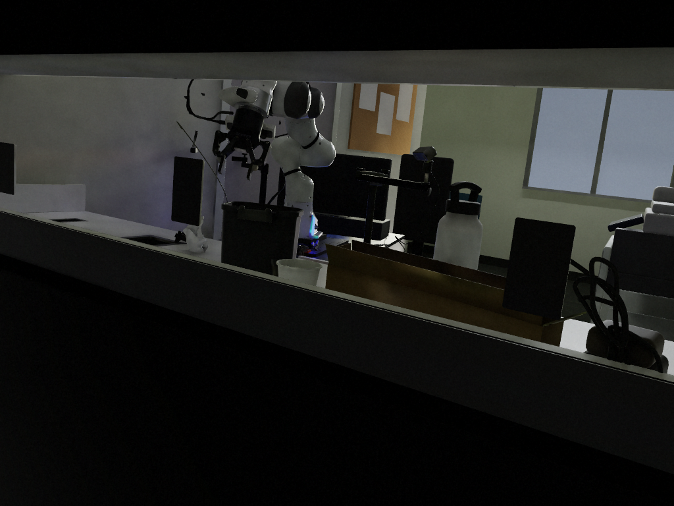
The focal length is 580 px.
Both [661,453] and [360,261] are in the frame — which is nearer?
[661,453]

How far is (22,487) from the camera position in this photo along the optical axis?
1.431 meters

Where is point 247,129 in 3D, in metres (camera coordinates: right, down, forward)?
(-0.224, -0.308, 1.440)

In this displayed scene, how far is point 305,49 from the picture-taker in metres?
0.861

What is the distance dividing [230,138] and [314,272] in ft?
1.869

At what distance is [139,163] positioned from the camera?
2429 millimetres

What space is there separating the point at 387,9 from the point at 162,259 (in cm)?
59.7

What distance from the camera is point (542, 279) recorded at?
70.9cm

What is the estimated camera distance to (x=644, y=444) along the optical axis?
660mm

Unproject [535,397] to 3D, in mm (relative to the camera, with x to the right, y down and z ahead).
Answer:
(249, 181, 723)

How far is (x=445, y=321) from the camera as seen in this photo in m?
0.800

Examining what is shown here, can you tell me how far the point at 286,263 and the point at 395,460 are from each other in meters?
0.414

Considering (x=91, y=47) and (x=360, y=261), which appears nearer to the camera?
(x=360, y=261)

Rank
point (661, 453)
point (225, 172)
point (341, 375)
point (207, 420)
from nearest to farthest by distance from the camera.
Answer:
point (661, 453) < point (341, 375) < point (207, 420) < point (225, 172)

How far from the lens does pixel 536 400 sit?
0.722 metres

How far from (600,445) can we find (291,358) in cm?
46.4

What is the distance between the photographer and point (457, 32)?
0.735 m
